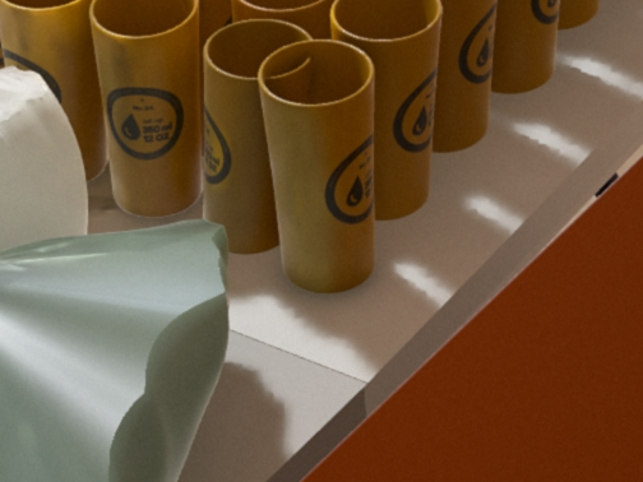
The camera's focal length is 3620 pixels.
measured depth of the gold plastic cup seen at [166, 138] (cm)	217
the spot at pixel [523, 365] z-depth (cm)	198
estimated 3D distance, the spot at pixel [152, 310] to the gold plastic cup seen at [166, 138] (cm)	24
the spot at pixel [282, 256] / the spot at pixel [479, 356] distance (cm)	20
the spot at pixel [368, 260] depth value (cm)	214
the spot at pixel [133, 97] depth estimate (cm)	215
measured depth of the spot at pixel [217, 125] (cm)	213
